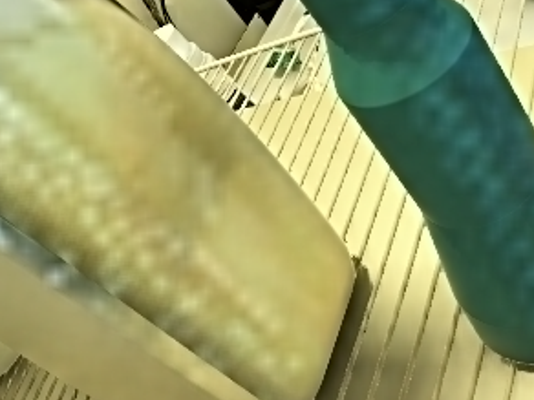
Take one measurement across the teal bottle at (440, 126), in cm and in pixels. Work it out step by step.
Actual size: about 3.5 cm
Opposite edges: (385, 160), (511, 84)
Size in the image = sqrt((511 - 385)^2 + (160 - 84)^2) = 147 px
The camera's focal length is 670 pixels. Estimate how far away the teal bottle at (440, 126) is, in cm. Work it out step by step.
Distance = focal length * actual size / size in the image = 670 * 3.5 / 147 = 16.0 cm
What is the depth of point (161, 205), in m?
0.184
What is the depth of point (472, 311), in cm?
19.6
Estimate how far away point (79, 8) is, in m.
0.174
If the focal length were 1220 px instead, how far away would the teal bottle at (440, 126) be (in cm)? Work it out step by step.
Distance = focal length * actual size / size in the image = 1220 * 3.5 / 147 = 29.0 cm
